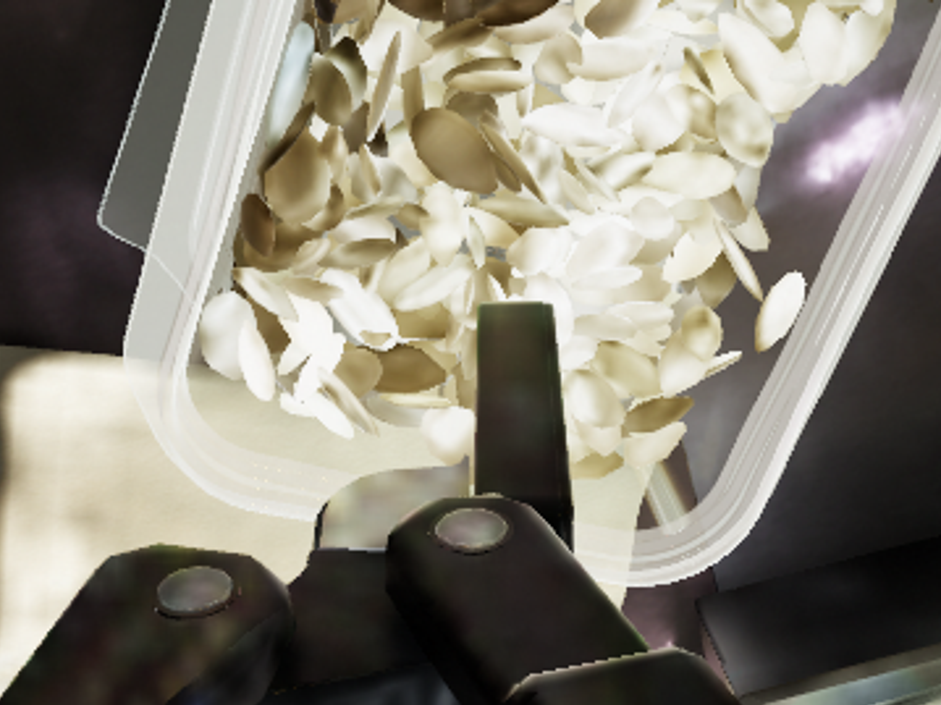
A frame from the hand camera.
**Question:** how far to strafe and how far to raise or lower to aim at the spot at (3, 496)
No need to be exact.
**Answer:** left 15 cm and down 15 cm

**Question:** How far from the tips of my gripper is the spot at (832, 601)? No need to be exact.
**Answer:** about 32 cm

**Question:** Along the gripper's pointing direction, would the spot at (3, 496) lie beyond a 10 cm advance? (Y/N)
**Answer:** Y

